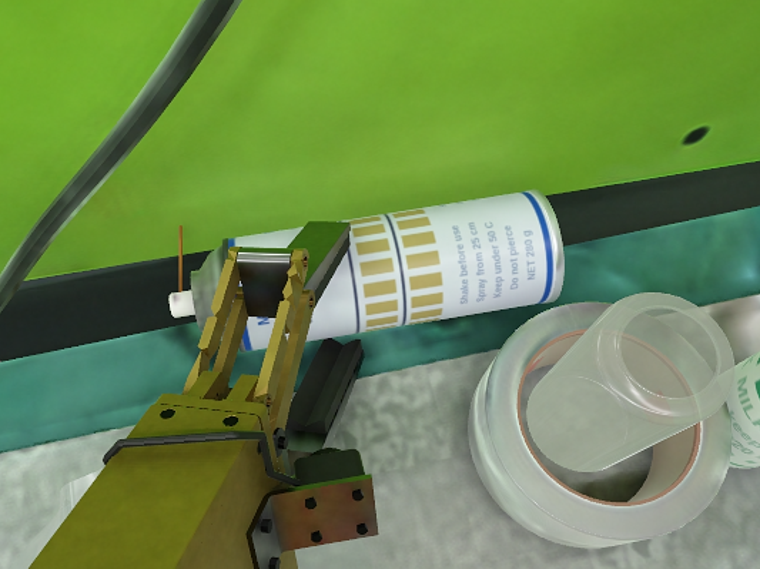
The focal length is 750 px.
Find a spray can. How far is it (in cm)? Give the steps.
Location: (482, 275)
Edge pixels: (420, 208), (438, 319)
Size in pixels = sqrt((438 - 420)^2 + (319 - 208)^2) = 112 px
Real size ≈ 5.8 cm
Depth = focal length * real size / size in pixels = 750 * 5.8 / 112 = 38.8 cm
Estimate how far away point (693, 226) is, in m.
0.437
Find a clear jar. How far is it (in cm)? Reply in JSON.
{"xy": [588, 401], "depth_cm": 29.2}
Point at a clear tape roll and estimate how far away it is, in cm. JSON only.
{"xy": [495, 418], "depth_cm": 32.9}
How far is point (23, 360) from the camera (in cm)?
41.8
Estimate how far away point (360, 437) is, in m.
0.377
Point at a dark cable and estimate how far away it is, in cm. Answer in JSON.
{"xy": [39, 237], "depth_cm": 25.8}
